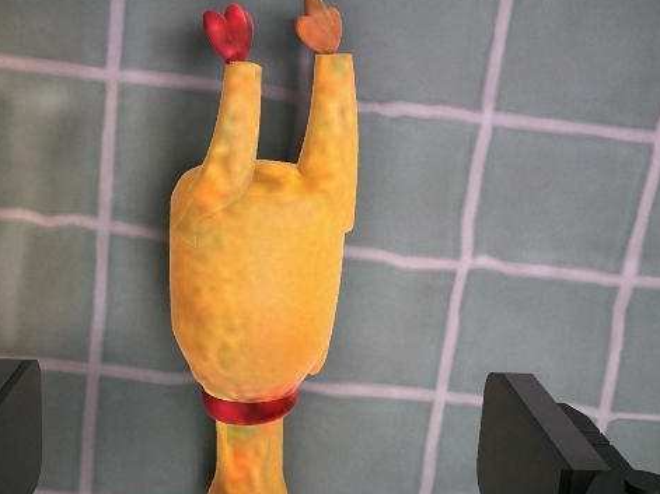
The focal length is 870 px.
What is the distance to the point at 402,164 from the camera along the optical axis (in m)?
0.229

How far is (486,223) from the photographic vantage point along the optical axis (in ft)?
0.768

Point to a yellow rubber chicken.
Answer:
(252, 349)

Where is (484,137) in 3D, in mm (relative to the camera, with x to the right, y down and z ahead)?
(40, -29, 229)

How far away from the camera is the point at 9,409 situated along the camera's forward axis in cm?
12.5

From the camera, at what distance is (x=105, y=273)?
22.9 cm

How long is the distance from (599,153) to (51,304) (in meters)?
0.150

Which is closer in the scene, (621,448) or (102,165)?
(102,165)

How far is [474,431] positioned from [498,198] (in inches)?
2.66

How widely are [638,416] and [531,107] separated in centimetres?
9.5

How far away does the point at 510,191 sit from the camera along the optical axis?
0.233 m

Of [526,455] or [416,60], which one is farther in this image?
[416,60]

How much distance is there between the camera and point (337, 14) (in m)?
0.203

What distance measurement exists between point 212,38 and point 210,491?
121 millimetres

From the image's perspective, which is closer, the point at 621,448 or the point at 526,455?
the point at 526,455

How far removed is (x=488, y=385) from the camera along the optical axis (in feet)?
0.479

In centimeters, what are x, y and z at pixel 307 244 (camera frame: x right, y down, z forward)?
(-0.5, -0.1, 20.0)

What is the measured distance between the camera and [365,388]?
243 millimetres
